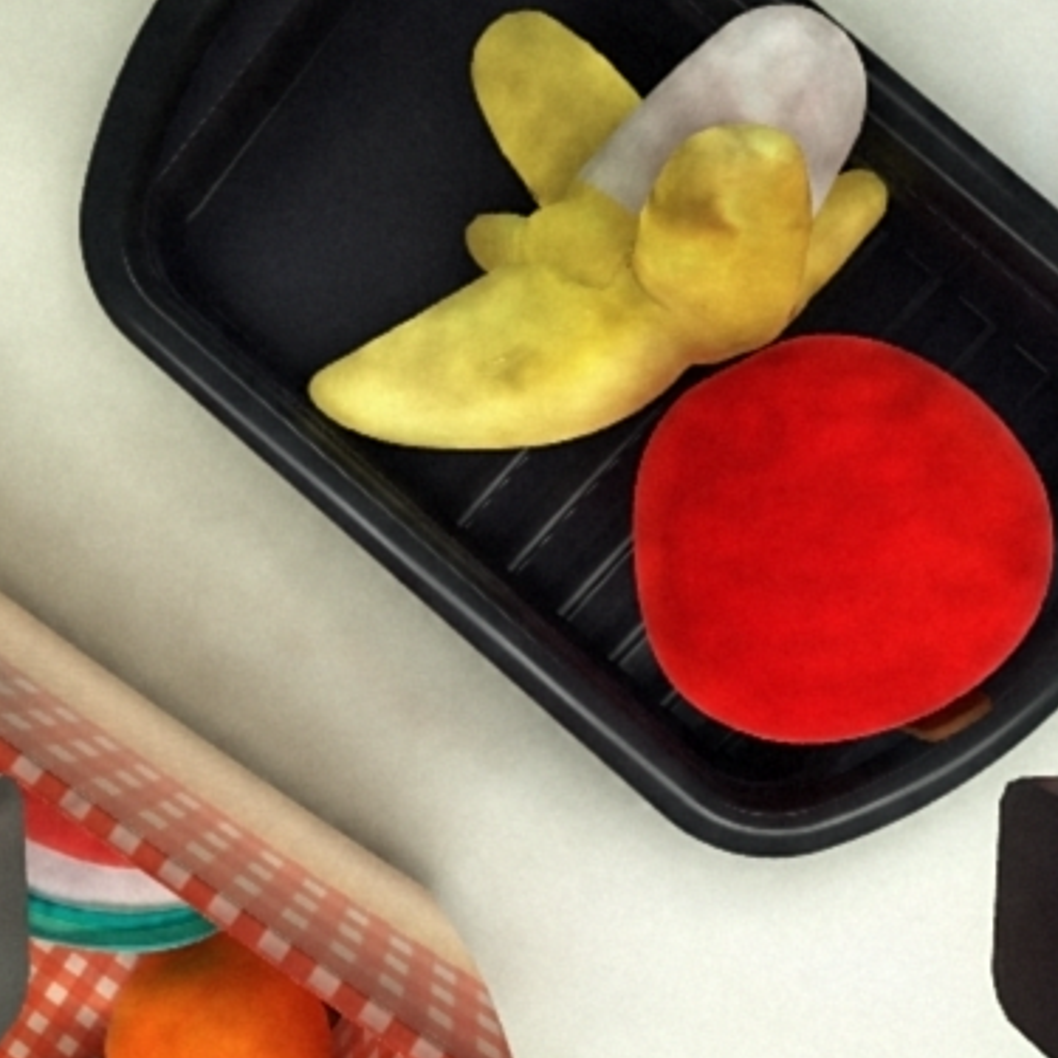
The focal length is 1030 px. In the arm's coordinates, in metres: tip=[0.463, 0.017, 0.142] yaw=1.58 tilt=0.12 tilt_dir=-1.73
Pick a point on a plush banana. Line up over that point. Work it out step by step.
Plush banana: at (613, 323)
Where the gripper would land: (536, 647)
Offset right in the picture ≈ 0.017 m
Offset up in the picture ≈ 0.069 m
Picture right, in the arm's axes = (cos(yaw), sin(yaw)) = (cos(1.58), sin(1.58)) = (-0.009, 1.000)
Picture up, in the arm's axes = (-sin(yaw), cos(yaw)) = (-1.000, -0.009)
Move = offset right · picture right + offset up · picture up = 0.017 · (-0.009, 1.000) + 0.069 · (-1.000, -0.009) = (-0.069, 0.016) m
Target = tip + move = (0.463, 0.017) + (-0.069, 0.016) = (0.394, 0.033) m
Distance to move = √((-0.069)² + 0.016²) = 0.071 m
Already lined up (within 0.02 m)? 0.071 ≥ 0.02, so no
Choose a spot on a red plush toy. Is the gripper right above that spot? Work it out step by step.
Red plush toy: at (898, 571)
Where the gripper would land: (536, 647)
Offset right in the picture ≈ 0.062 m
Offset up in the picture ≈ 0.021 m
Picture right, in the arm's axes = (cos(yaw), sin(yaw)) = (cos(1.58), sin(1.58)) = (-0.009, 1.000)
Picture up, in the arm's axes = (-sin(yaw), cos(yaw)) = (-1.000, -0.009)
Move = offset right · picture right + offset up · picture up = 0.062 · (-0.009, 1.000) + 0.021 · (-1.000, -0.009) = (-0.022, 0.062) m
Target = tip + move = (0.463, 0.017) + (-0.022, 0.062) = (0.441, 0.079) m
Distance to move = √((-0.022)² + 0.062²) = 0.066 m
Lined up (within 0.02 m)? 0.066 ≥ 0.02, so no
